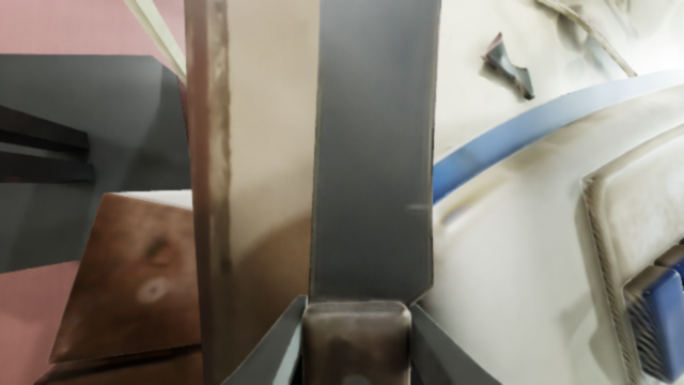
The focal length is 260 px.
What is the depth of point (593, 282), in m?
0.097
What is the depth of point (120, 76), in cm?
80.7
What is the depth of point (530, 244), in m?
0.087
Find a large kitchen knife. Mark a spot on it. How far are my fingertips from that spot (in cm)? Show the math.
Where the fingertips would meet: at (352, 311), depth ≈ 8.1 cm
Large kitchen knife: at (373, 122), depth ≈ 6.7 cm
Forward = object depth - fingertip depth = 6.7 - 8.1 = -1.4 cm
Right of the fingertips ≈ 0.5 cm
Down from the fingertips ≈ -5.4 cm
Straight-line distance = √(forward² + right² + down²) = √((-1.4)² + 0.5² + (-5.4)²) = 5.6 cm
